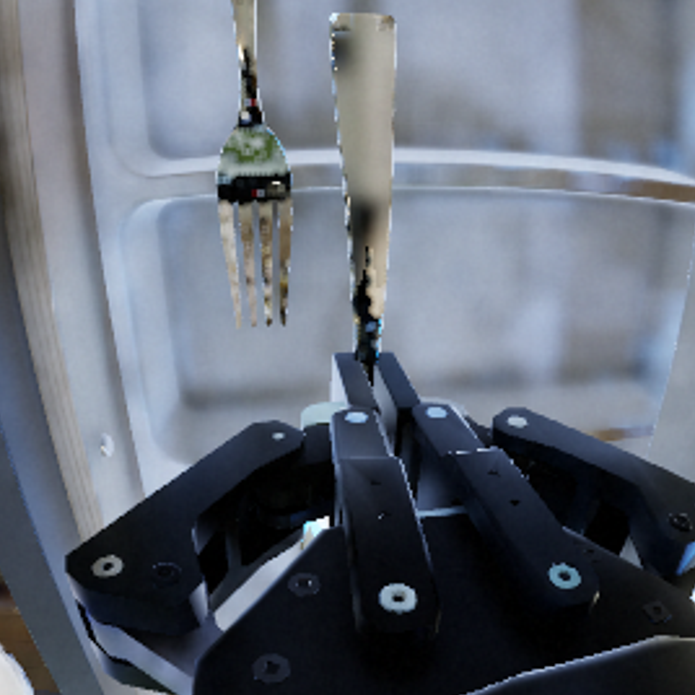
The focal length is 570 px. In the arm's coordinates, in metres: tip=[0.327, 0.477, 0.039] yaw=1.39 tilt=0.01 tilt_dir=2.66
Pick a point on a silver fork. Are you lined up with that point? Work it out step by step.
Silver fork: at (258, 159)
Going straight down, the gripper lands at: (324, 294)
Offset right in the image ≈ -0.028 m
Offset up in the image ≈ 0.064 m
Image right, in the arm's axes = (cos(yaw), sin(yaw)) = (cos(1.39), sin(1.39)) = (0.180, 0.984)
Image up, in the arm's axes = (-sin(yaw), cos(yaw)) = (-0.984, 0.180)
Move = offset right × image right + offset up × image up = -0.028 × (0.180, 0.984) + 0.064 × (-0.984, 0.180) = (-0.068, -0.016) m
Goal = tip + move = (0.327, 0.477) + (-0.068, -0.016) = (0.259, 0.461) m
Distance to move = √((-0.068)² + (-0.016)²) = 0.070 m
Lined up (within 0.02 m)? 0.070 ≥ 0.02, so no
